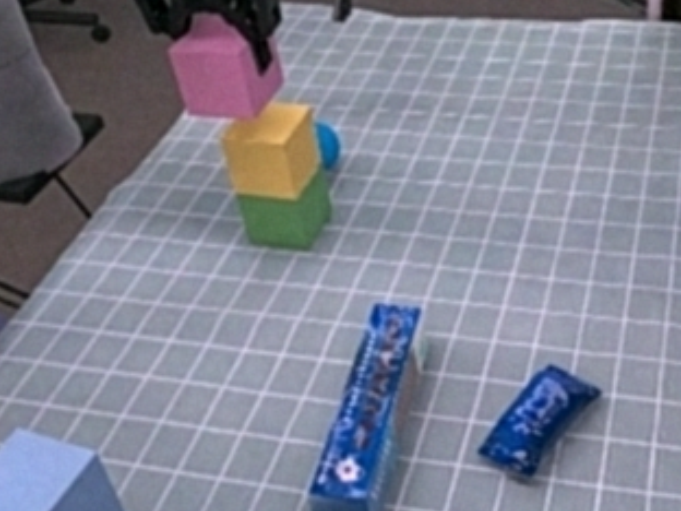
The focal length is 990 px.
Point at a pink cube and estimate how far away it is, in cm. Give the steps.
Position in the image: (208, 70)
Edges: (174, 67), (281, 67)
Span in pixels = 281 - 174 = 107 px
Physical span ≈ 10.1 cm
Distance = focal length * physical span / span in pixels = 990 * 10.1 / 107 = 93.4 cm
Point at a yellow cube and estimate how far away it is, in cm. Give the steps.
Position in the image: (267, 143)
Edges: (227, 162), (318, 144)
Span in pixels = sqrt((318 - 227)^2 + (162 - 144)^2) = 93 px
Physical span ≈ 9.6 cm
Distance = focal length * physical span / span in pixels = 990 * 9.6 / 93 = 102.2 cm
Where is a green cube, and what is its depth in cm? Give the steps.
Position in the image: (284, 223)
Edges: (244, 226), (331, 201)
Span in pixels = sqrt((331 - 244)^2 + (226 - 201)^2) = 91 px
Physical span ≈ 9.9 cm
Distance = focal length * physical span / span in pixels = 990 * 9.9 / 91 = 107.7 cm
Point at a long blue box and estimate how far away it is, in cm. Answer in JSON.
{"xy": [365, 429], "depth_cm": 78.7}
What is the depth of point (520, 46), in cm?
137.6
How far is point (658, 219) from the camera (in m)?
1.05
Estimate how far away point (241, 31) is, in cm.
88.2
